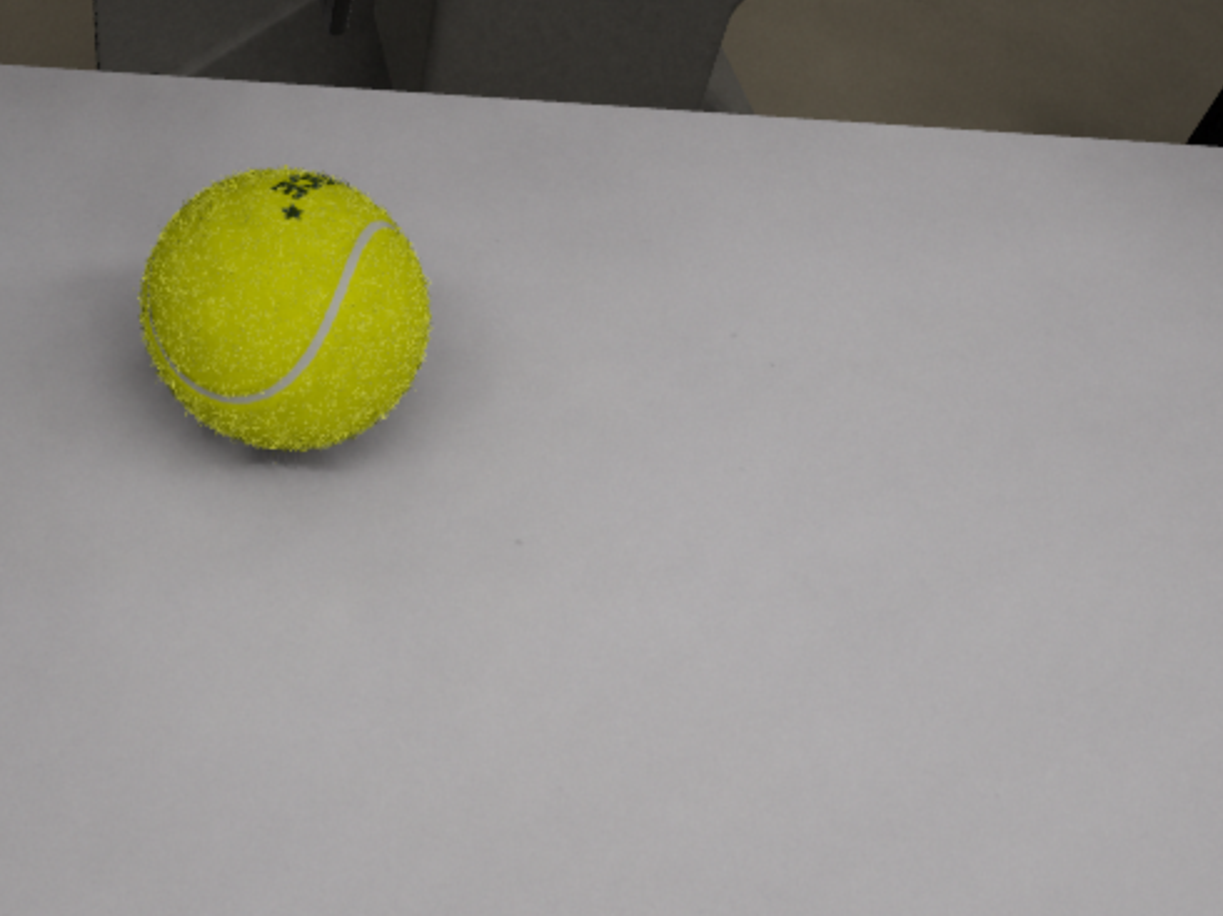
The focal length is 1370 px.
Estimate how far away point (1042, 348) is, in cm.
45.5
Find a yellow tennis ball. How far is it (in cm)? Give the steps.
Pixel: (285, 263)
Edge pixels: (140, 285), (428, 333)
Apparent size = √((428 − 140)² + (333 − 285)²) = 292 px
Physical size ≈ 6.5 cm
Depth = focal length × physical size ÷ apparent size = 1370 × 6.5 ÷ 292 = 30.5 cm
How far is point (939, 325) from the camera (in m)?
0.448
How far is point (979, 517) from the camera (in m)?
0.395
